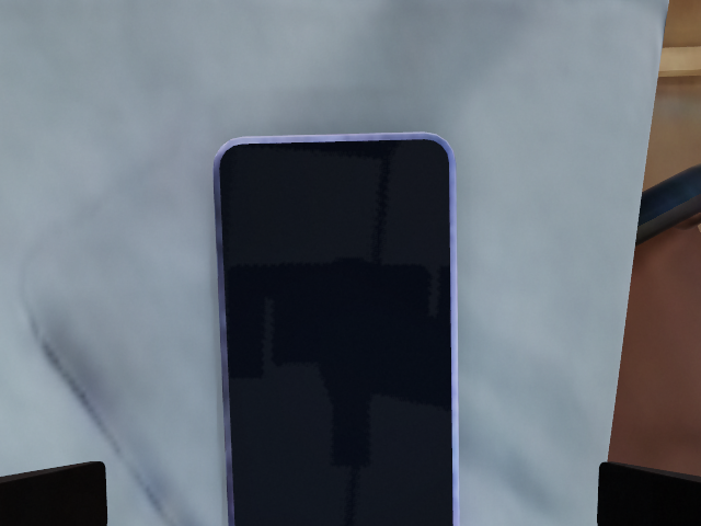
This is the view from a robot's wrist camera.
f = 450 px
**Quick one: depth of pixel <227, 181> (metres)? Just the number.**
0.142

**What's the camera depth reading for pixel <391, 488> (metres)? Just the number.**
0.148

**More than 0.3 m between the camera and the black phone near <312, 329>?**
No

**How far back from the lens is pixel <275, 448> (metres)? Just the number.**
0.148

